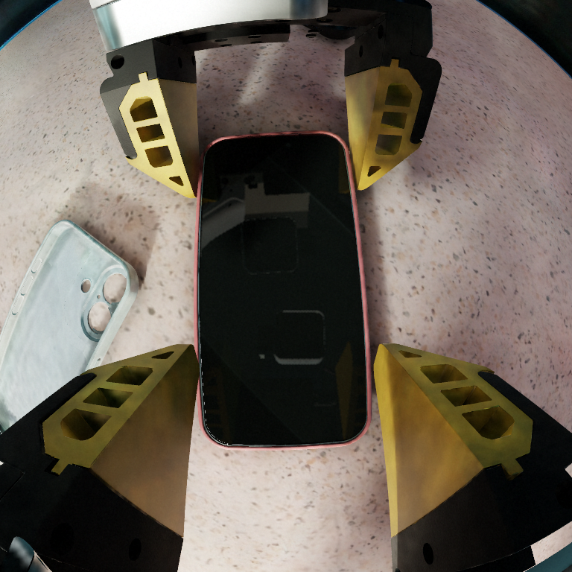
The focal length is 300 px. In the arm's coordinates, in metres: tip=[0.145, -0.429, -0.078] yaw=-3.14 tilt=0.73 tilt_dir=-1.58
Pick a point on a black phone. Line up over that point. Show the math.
Black phone: at (295, 361)
Going straight down, the gripper lands at: (285, 354)
Gap right in the picture ~ 0.004 m
Gap up in the picture ~ -0.003 m
Picture right, in the arm's axes = (cos(yaw), sin(yaw)) = (cos(-3.14), sin(-3.14)) = (-1.000, -0.002)
Picture up, in the arm's axes = (-sin(yaw), cos(yaw)) = (0.002, -1.000)
Move = gap right * picture right + gap up * picture up = 0.004 * (-1.000, -0.002) + (-0.003) * (0.002, -1.000) = (-0.004, 0.003) m
Goal = tip + move = (0.145, -0.429) + (-0.004, 0.003) = (0.141, -0.426) m
Length of the move = sqrt((-0.004)**2 + 0.003**2) = 0.005 m
Already lined up (within 0.02 m)? 0.005 < 0.02, so yes
